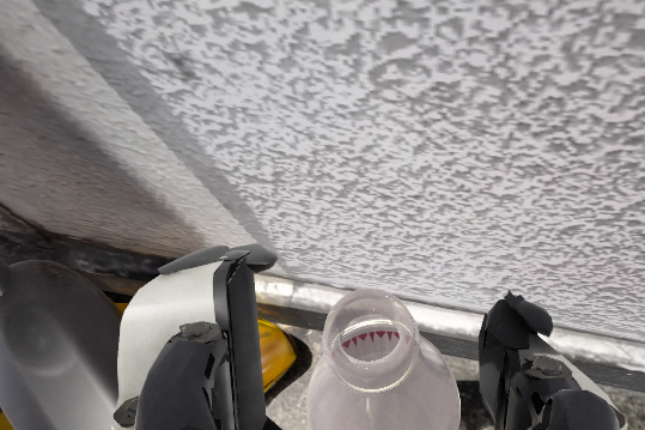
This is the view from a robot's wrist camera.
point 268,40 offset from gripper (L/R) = left 4 centimetres
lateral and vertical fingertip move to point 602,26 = right 7 centimetres / up 9 centimetres
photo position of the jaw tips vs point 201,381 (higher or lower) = higher
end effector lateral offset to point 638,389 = right 24 centimetres
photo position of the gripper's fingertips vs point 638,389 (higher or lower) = higher
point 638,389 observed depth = 41 centimetres
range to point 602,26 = 15 centimetres
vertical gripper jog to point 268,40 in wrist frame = up 9 centimetres
